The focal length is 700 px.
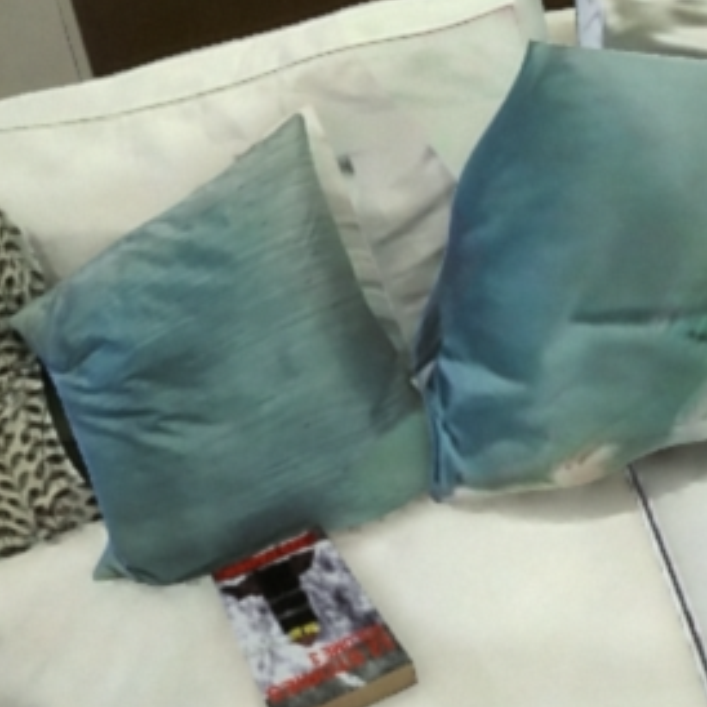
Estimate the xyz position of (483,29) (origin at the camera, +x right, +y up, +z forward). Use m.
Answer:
(0.134, 0.332, 0.661)

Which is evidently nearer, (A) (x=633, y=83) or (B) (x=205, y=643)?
(A) (x=633, y=83)

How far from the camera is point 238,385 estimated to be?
23.45 inches

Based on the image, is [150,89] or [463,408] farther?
[150,89]

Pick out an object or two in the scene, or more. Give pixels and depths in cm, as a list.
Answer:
- paperback book (328, 669): 47.3 cm
- blue pillow (623, 274): 51.4 cm
- teal pillow (264, 354): 59.7 cm

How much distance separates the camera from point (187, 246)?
0.637m

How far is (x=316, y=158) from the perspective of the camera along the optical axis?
64.3 centimetres

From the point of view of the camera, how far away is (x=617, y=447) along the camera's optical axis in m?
0.543

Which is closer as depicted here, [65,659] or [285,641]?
[285,641]

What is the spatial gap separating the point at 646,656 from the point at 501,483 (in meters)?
0.191

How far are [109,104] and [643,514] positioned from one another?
724 millimetres

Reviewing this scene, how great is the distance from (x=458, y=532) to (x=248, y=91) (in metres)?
0.495

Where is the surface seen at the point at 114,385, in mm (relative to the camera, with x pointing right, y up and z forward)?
(-219, -34, 624)

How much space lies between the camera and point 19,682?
0.535 metres

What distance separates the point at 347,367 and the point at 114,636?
32.0cm

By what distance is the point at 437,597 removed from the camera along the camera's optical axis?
1.791ft

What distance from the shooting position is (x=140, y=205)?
0.764 meters

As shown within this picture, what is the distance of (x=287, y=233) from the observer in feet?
2.019
